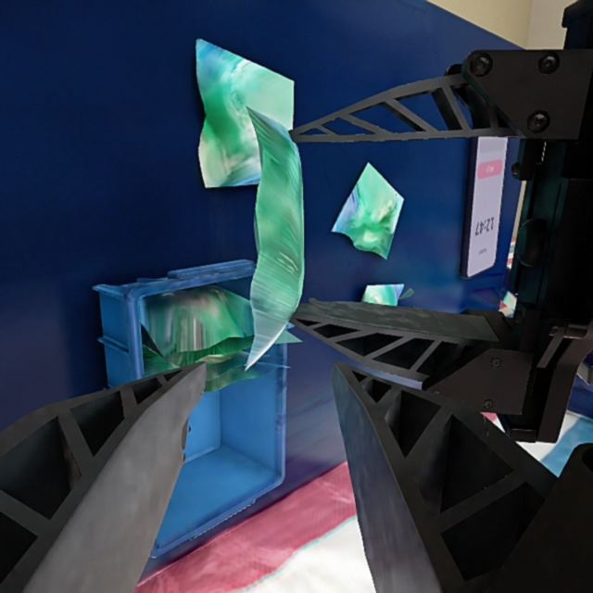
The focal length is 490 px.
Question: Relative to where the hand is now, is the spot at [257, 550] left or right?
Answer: left

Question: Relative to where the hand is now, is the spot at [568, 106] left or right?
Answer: right

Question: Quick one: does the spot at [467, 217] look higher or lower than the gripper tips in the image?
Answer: higher

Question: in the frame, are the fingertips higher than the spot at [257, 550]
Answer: yes

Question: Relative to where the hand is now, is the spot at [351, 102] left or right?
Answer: right

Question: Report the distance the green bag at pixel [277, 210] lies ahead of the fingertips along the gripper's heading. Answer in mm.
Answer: 44

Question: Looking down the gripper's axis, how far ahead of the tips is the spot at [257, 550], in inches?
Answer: 7.1

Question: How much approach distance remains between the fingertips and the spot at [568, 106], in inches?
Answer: 1.6

